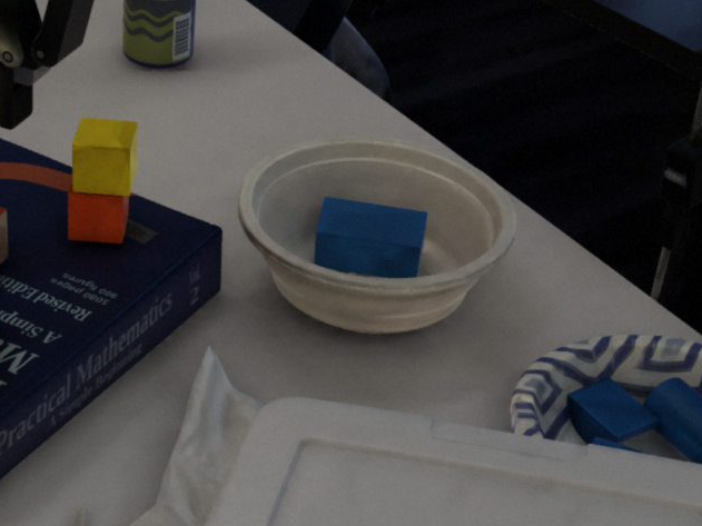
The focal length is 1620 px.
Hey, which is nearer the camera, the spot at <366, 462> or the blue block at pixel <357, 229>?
spot at <366, 462>
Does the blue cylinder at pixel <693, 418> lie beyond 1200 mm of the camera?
nope
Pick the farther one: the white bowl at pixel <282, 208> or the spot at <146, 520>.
white bowl at pixel <282, 208>
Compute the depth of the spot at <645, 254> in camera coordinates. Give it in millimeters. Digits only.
2384
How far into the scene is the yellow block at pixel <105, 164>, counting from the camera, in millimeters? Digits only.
847
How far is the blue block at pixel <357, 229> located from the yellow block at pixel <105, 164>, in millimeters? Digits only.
156
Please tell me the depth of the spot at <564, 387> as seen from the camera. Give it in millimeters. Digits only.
843
